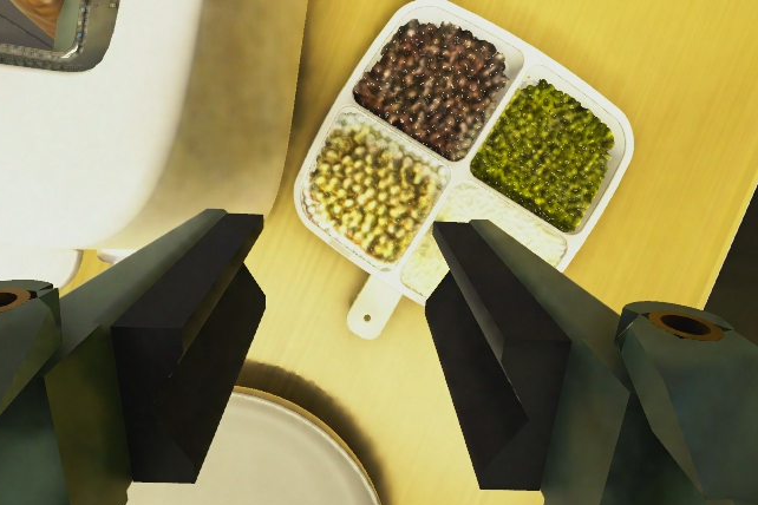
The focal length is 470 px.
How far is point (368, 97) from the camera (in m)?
0.27
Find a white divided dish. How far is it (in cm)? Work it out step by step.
Location: (378, 293)
Opposite edges: (355, 333), (537, 48)
Size in the image = √((537 − 355)² + (333 − 48)²) = 338 px
True size ≈ 19.1 cm
Distance = focal length × true size ÷ size in the image = 470 × 19.1 ÷ 338 = 26.6 cm
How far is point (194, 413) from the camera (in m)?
0.06
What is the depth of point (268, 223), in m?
0.29
